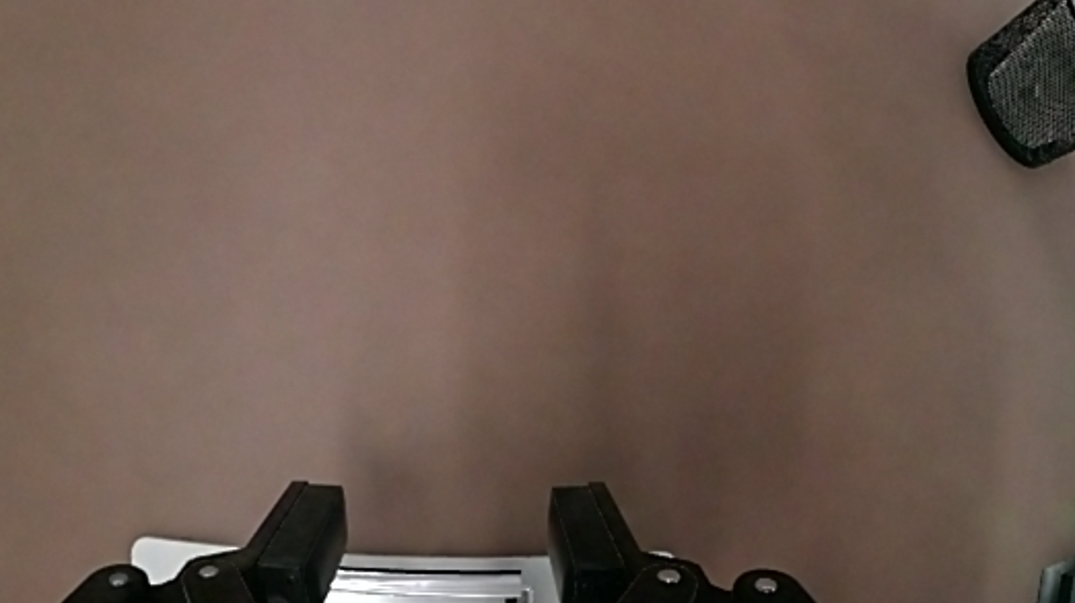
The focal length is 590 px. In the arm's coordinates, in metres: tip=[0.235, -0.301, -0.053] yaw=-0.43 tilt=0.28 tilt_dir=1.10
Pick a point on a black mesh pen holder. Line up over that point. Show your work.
Black mesh pen holder: at (1022, 157)
Where the gripper would land: (452, 486)
Offset right in the image ≈ 0.327 m
Offset up in the image ≈ 0.160 m
Image right, in the arm's axes = (cos(yaw), sin(yaw)) = (cos(-0.43), sin(-0.43)) = (0.909, -0.417)
Image up, in the arm's axes = (-sin(yaw), cos(yaw)) = (0.417, 0.909)
Move = offset right × image right + offset up × image up = 0.327 × (0.909, -0.417) + 0.160 × (0.417, 0.909) = (0.364, 0.009) m
Target = tip + move = (0.235, -0.301) + (0.364, 0.009) = (0.599, -0.292) m
Length of the move = √(0.364² + 0.009²) = 0.364 m
Lined up before the move (within 0.02 m)? 0.364 ≥ 0.02, so no
